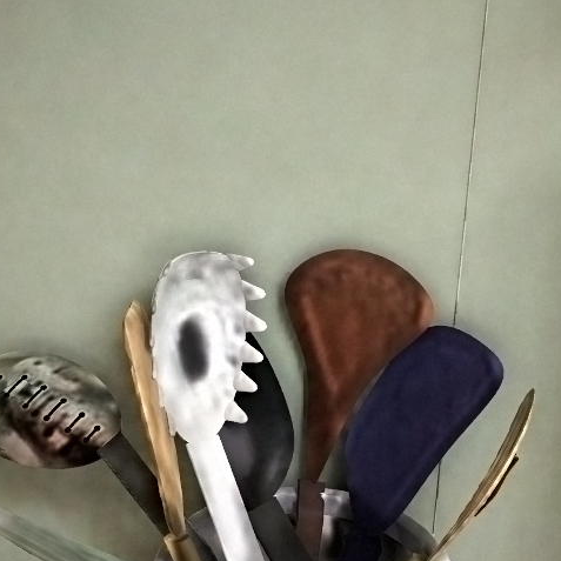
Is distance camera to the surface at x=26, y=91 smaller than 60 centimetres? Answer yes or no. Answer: Yes.
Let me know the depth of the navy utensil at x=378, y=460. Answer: 50.4 centimetres.
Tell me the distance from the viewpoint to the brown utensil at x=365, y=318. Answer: 49.6 centimetres.
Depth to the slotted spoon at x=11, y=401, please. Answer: 48.8 centimetres.
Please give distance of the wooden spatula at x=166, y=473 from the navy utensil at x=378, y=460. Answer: 11.3 centimetres.
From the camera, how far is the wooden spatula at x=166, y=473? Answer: 44.8 centimetres.
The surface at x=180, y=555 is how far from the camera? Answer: 45.5 centimetres.
